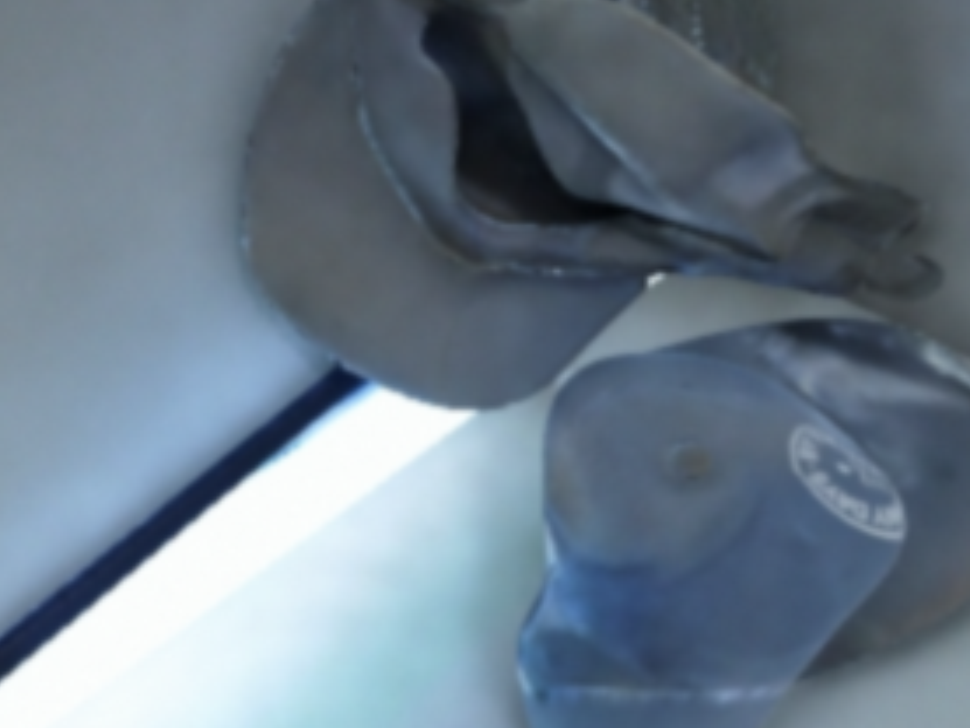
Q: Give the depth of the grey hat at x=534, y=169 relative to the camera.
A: 0.53 meters.
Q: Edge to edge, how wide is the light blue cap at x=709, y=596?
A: 0.14 meters.
